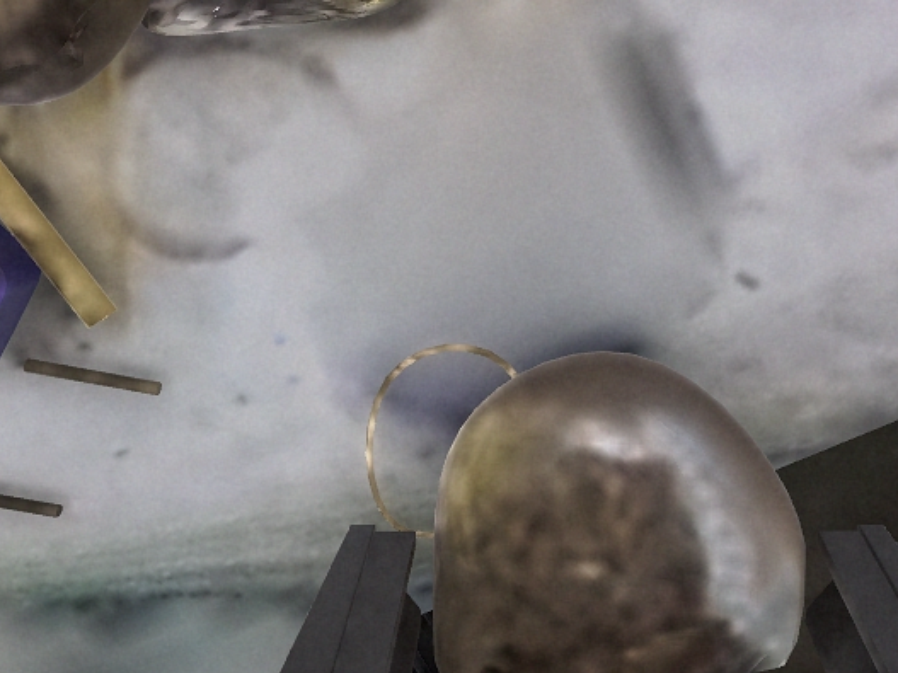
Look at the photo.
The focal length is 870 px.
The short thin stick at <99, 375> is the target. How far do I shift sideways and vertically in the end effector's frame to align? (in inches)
4.2 in to the left, then 1.1 in up
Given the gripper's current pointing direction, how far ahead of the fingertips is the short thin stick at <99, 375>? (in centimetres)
About 1.9 cm
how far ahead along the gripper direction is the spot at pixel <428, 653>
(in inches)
About 11.5 in
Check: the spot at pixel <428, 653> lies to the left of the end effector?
Yes
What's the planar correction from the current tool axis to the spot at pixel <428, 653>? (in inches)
3.3 in to the left, then 11.8 in down
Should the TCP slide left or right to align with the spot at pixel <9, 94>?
Left
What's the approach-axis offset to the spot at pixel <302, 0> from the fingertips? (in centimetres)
About 1.9 cm
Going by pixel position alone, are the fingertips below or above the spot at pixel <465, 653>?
Above
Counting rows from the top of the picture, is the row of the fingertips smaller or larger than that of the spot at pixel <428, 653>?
Smaller
